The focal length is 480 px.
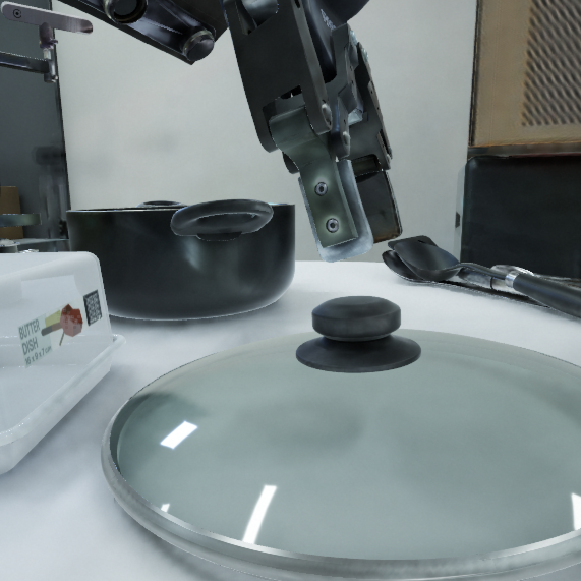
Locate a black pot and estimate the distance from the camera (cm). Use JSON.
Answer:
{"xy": [150, 254], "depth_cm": 42.0}

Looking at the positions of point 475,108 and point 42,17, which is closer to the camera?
point 475,108

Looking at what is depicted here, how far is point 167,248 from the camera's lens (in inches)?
16.49

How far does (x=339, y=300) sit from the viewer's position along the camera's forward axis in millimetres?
237

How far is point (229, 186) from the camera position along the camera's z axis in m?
1.79

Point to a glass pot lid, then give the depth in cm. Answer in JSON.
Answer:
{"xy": [286, 477], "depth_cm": 15.3}

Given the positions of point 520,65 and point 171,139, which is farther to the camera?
point 171,139

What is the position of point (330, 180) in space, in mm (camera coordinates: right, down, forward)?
(15, -42, 180)

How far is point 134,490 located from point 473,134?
0.81 metres

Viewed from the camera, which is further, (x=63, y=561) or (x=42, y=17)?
(x=42, y=17)

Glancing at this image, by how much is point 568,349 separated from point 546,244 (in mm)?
615

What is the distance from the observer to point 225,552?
0.14 m

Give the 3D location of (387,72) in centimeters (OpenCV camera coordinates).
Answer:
(31.0, -70.2, 153.7)

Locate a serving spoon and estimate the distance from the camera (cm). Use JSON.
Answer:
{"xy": [396, 268], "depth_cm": 66.5}

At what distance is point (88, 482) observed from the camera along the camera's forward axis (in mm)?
193

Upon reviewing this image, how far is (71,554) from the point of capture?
154 millimetres

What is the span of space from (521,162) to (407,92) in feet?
2.50

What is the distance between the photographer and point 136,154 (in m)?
1.90

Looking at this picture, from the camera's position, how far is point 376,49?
1.53 meters

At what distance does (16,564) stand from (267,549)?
0.08m
